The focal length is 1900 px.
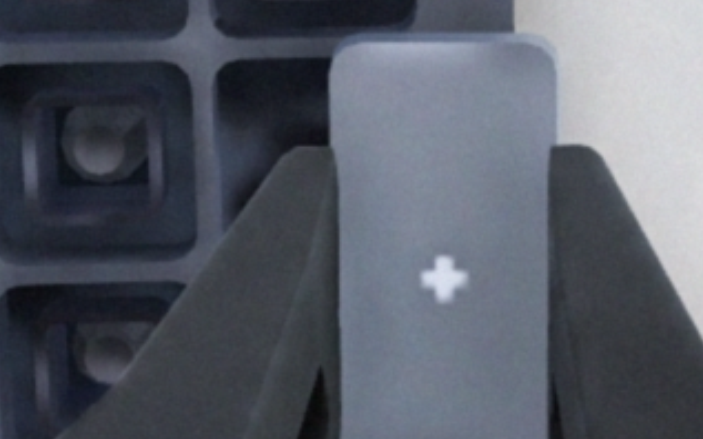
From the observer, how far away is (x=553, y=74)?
0.417 feet

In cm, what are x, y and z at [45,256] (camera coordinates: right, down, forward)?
(-2.6, 0.3, 16.8)

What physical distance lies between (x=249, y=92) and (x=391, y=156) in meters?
0.040

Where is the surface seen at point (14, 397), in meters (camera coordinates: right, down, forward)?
(-0.030, 0.016, 0.174)

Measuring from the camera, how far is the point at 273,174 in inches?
4.81

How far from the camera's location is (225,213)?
0.558ft

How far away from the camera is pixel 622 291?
10.4 centimetres

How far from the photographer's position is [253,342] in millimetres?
101

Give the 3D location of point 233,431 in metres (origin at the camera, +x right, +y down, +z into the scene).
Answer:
(-0.006, 0.010, 0.093)

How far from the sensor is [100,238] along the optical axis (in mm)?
171

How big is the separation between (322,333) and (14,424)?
6.3 centimetres

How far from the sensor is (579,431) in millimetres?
96

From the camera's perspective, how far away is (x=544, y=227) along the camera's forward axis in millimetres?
129

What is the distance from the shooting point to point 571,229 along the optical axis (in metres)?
0.112
